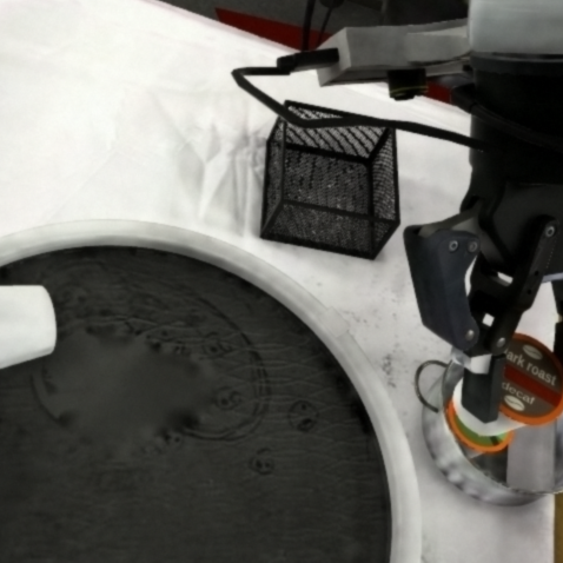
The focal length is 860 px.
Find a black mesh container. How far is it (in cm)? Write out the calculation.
Position in the image: (267, 223)
Edges: (264, 181), (399, 196)
Size in the image = √((399 - 264)² + (196 - 181)²) = 136 px
Real size ≈ 11.8 cm
Distance = focal length · real size / size in the image = 860 · 11.8 / 136 = 74.6 cm
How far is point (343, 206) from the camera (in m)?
0.76
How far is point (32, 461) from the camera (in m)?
0.41
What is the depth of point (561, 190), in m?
0.39
